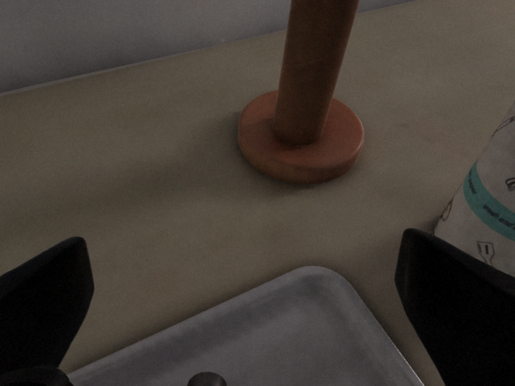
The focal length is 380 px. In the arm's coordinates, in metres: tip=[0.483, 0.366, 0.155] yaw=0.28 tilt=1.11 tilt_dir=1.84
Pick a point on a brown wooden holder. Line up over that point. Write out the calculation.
Brown wooden holder: pixel (335, 158)
Where the gripper would land: (237, 384)
Gap right in the image ≈ 0.090 m
Gap up in the image ≈ 0.187 m
Image right, in the arm's axes = (cos(yaw), sin(yaw)) = (cos(0.28), sin(0.28)) = (0.961, 0.276)
Image up, in the arm's axes = (-sin(yaw), cos(yaw)) = (-0.276, 0.961)
Move = gap right × image right + gap up × image up = 0.090 × (0.961, 0.276) + 0.187 × (-0.276, 0.961) = (0.035, 0.205) m
New position = tip + move = (0.483, 0.366) + (0.035, 0.205) = (0.518, 0.571) m
Distance to move = √(0.035² + 0.205²) = 0.208 m
Lined up before moving (within 0.02 m)? 0.208 ≥ 0.02, so no
